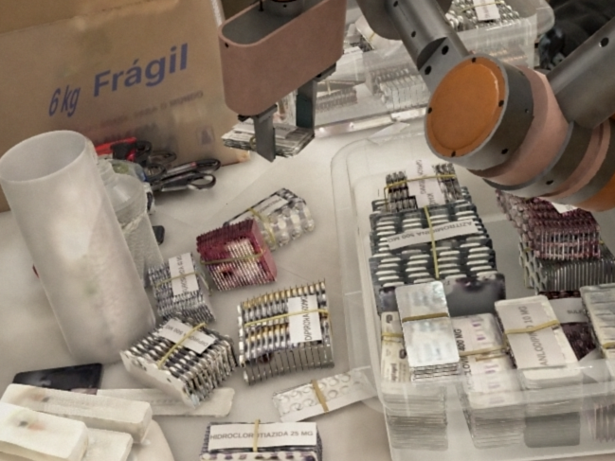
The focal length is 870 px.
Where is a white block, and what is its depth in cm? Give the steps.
Position in the image: (9, 436)
Edge pixels: (29, 457), (40, 412)
Size in pixels = sqrt((40 - 29)^2 + (457 - 412)^2) = 46 px
Real size: about 3.9 cm
Distance from the camera = focal length * real size / size in pixels = 870 * 3.9 / 46 = 73.8 cm
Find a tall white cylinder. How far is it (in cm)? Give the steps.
Position in the image: (81, 301)
Edge pixels: (34, 265), (121, 231)
Size in pixels = sqrt((121 - 34)^2 + (265 - 231)^2) = 93 px
Real size: about 9.1 cm
Distance from the camera = focal length * real size / size in pixels = 870 * 9.1 / 93 = 85.1 cm
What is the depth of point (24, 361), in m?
0.944
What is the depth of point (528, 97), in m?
0.467
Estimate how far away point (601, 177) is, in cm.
49.9
